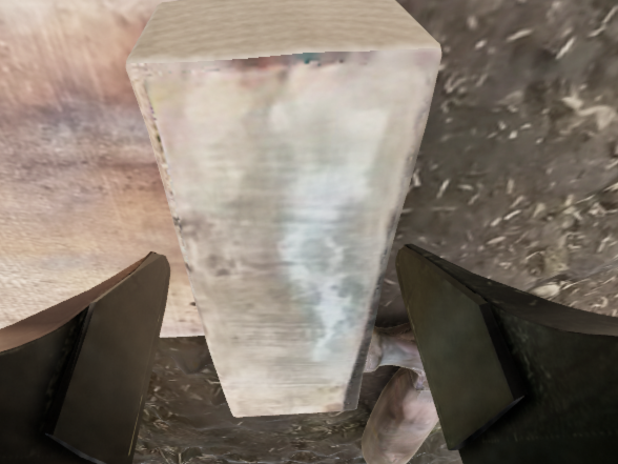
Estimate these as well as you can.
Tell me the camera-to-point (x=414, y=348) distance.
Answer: around 22.3 cm
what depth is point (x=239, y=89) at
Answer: around 7.4 cm
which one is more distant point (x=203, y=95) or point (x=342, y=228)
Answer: point (x=342, y=228)
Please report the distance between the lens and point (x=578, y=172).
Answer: around 18.0 cm
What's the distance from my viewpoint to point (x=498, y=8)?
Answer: around 13.0 cm
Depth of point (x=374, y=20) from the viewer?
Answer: around 7.9 cm
